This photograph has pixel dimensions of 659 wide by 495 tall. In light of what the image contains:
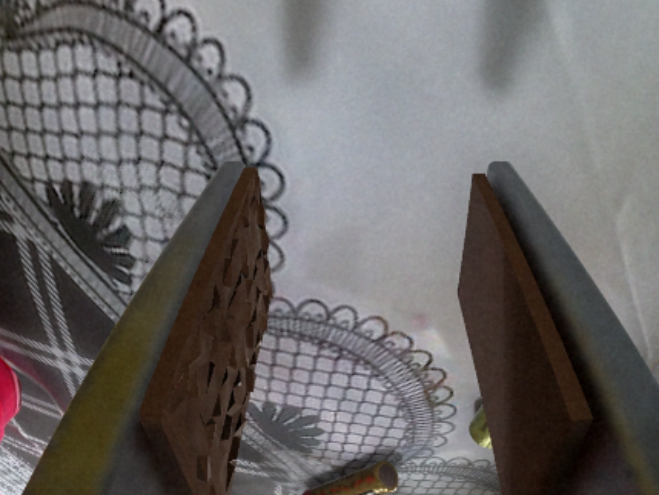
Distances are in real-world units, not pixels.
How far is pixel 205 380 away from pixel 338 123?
0.07 metres

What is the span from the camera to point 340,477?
0.20m

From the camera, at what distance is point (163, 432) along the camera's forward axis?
0.04 meters

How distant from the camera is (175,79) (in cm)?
10.2

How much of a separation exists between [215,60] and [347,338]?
87 mm

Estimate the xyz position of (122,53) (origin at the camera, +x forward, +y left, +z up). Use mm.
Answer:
(100, 48, 43)

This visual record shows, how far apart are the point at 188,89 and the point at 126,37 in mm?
19

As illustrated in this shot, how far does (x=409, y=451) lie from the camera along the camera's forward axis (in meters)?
0.18

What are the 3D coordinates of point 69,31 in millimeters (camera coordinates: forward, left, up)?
(97, 62, 48)

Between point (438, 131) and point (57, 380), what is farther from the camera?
point (57, 380)

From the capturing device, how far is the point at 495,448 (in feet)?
0.19

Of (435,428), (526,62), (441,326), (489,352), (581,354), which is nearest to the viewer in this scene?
(581,354)

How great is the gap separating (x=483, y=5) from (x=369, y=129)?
0.118 feet

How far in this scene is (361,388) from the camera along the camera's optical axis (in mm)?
160

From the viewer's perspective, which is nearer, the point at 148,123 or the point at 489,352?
the point at 489,352

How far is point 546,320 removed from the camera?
0.152ft

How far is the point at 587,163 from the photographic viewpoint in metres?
0.10
